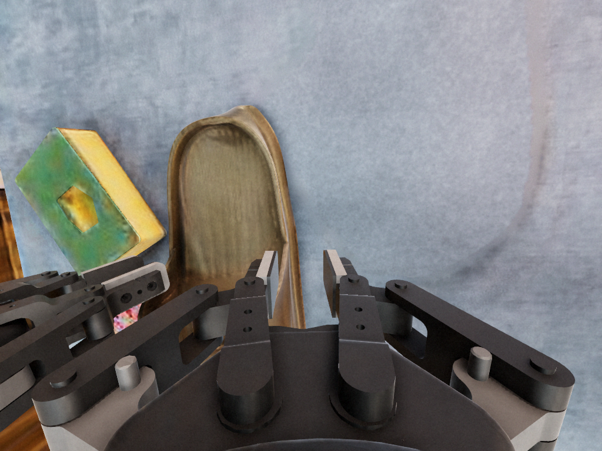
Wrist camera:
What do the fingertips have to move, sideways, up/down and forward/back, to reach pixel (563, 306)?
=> 18.0 centimetres to the right / 3.6 centimetres down / 1.8 centimetres forward
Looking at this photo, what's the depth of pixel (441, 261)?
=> 19.8 centimetres
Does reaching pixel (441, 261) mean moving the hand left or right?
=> right
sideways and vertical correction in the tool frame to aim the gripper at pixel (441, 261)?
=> 10.4 centimetres to the right / 1.2 centimetres down
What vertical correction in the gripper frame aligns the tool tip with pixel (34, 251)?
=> 4.1 centimetres down
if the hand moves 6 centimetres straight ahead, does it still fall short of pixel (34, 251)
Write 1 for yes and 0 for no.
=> 1
